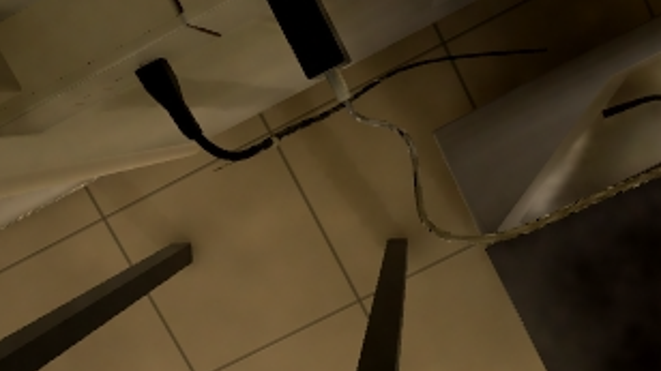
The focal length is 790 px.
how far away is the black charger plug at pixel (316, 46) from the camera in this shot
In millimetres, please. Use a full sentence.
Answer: The black charger plug at pixel (316, 46) is at a depth of 419 millimetres.
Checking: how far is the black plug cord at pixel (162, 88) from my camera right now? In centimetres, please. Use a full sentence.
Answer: The camera is separated from the black plug cord at pixel (162, 88) by 44.5 centimetres.
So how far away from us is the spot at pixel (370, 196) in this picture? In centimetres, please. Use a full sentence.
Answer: The distance from the camera to the spot at pixel (370, 196) is 167.1 centimetres.
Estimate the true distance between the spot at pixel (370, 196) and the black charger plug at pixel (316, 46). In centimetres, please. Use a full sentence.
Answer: The distance separating the spot at pixel (370, 196) and the black charger plug at pixel (316, 46) is roughly 125.9 centimetres.
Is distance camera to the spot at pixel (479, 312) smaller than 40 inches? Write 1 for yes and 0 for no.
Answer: 0
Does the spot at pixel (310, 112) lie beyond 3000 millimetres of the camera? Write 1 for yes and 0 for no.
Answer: 0
